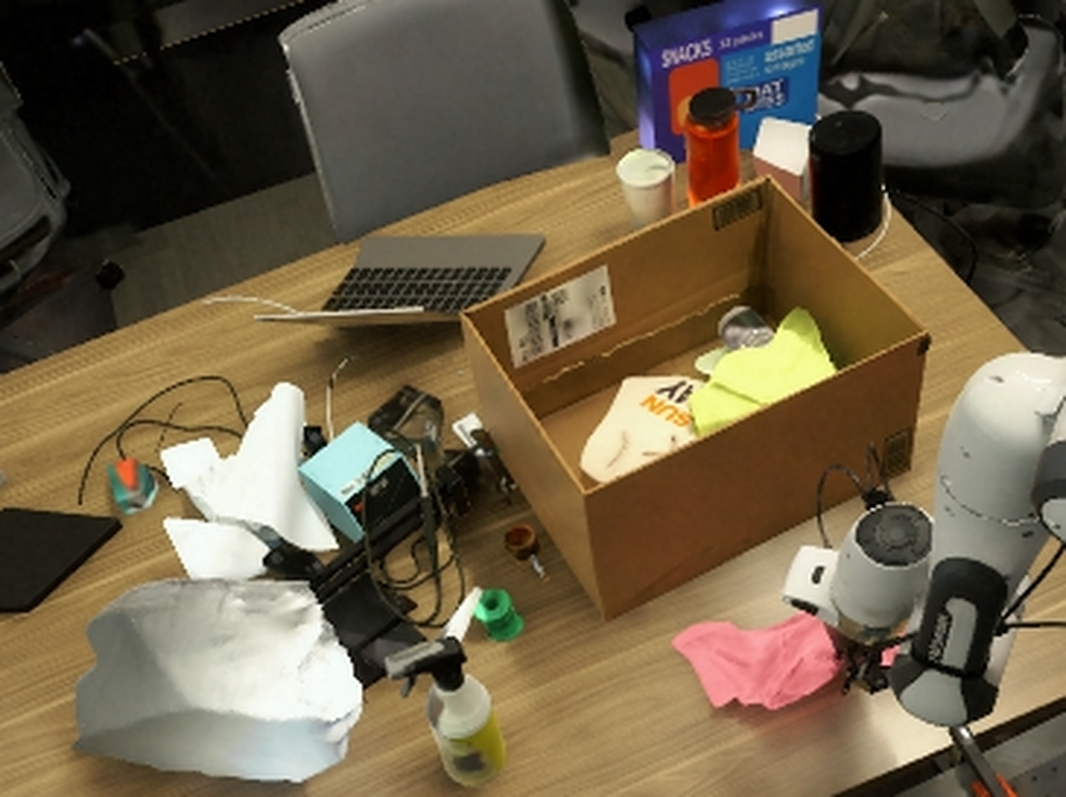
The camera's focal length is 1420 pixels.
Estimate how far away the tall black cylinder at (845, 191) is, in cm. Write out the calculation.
True span ≈ 18.9 cm
Edges: (843, 111), (847, 242)
Span in the image = √((847 - 843)² + (242 - 111)²) = 131 px
Depth = focal length · true span / span in the image = 1420 · 18.9 / 131 = 204.9 cm
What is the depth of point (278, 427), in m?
1.944
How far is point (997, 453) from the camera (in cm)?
106.4
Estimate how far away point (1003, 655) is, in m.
1.321
